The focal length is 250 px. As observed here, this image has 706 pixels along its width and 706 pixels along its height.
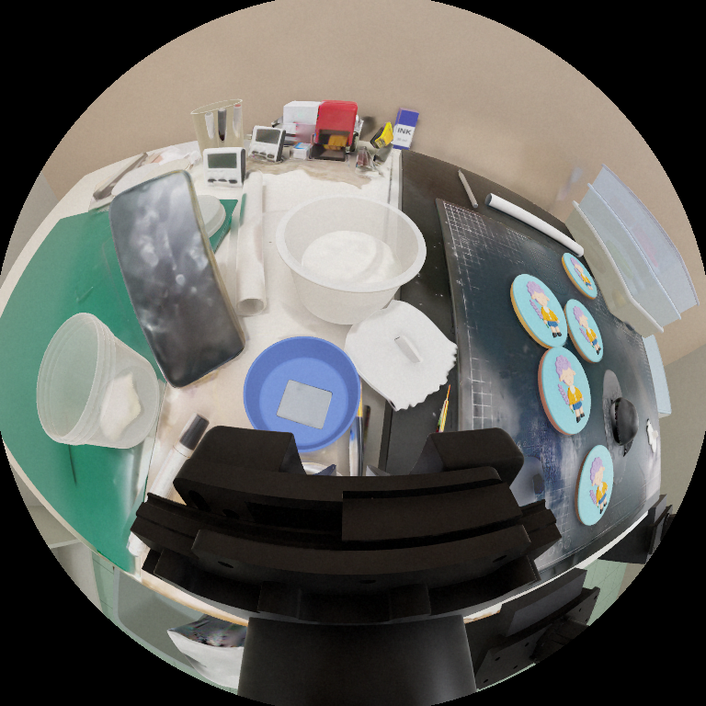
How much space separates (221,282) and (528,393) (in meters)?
0.28

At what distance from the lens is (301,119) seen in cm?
31.0

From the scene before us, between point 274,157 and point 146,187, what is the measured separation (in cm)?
28.7

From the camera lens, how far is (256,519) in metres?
0.04

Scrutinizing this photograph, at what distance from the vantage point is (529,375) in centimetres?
20.0

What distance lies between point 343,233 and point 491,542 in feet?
0.78

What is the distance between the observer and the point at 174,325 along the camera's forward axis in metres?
0.15

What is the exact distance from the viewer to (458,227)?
0.27m

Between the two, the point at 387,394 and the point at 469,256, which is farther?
the point at 469,256

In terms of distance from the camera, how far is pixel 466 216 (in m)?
0.28

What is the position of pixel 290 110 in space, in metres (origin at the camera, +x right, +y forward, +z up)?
(-0.113, 0.290, 0.442)

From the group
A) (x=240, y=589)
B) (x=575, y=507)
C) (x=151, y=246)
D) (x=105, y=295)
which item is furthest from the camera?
(x=105, y=295)

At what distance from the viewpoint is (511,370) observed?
19.9 cm

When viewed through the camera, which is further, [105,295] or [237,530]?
[105,295]

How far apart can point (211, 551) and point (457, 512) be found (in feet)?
0.12

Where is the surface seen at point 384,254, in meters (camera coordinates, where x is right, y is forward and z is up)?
(0.028, 0.210, 0.088)

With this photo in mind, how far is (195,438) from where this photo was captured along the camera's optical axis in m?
0.15
